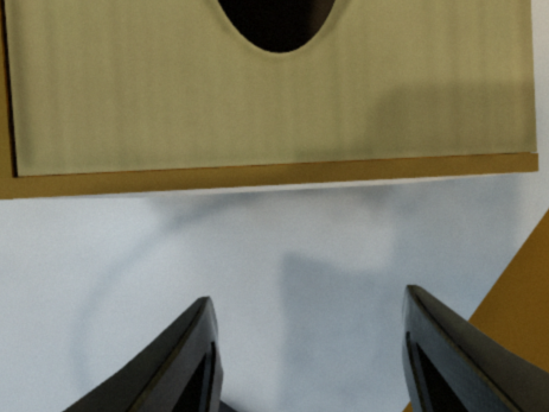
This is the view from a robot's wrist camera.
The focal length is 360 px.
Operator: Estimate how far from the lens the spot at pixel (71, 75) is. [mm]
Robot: 77
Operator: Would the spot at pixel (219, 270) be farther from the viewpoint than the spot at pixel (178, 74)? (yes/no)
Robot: Yes
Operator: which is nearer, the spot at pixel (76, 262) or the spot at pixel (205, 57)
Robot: spot at pixel (205, 57)
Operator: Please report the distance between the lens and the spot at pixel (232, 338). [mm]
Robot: 161
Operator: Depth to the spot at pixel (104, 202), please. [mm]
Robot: 161
